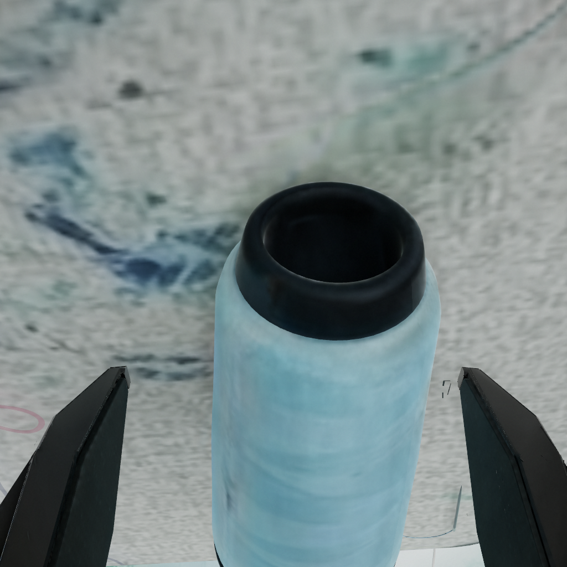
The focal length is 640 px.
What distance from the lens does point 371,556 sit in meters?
0.140

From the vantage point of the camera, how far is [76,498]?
0.336 ft

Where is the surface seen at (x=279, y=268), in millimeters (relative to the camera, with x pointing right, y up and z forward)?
(-1, 2, 94)

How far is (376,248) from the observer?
0.369ft

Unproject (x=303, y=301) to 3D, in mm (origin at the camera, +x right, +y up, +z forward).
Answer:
(3, -3, 92)

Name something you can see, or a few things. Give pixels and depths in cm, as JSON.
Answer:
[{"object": "light blue thread spool", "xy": [337, 352], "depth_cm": 9.5}]

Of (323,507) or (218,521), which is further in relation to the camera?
(218,521)

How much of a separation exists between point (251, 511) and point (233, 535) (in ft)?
0.060

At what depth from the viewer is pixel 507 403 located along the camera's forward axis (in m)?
0.120

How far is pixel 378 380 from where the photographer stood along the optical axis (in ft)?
0.321

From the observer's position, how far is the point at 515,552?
10.4 centimetres

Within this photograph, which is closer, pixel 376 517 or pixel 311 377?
pixel 311 377

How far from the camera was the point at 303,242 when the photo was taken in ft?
0.380

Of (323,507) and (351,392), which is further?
(323,507)

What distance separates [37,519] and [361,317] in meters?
0.058

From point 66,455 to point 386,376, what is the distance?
5.4cm

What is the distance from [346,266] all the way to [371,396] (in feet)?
0.096

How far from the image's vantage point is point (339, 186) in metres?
0.108
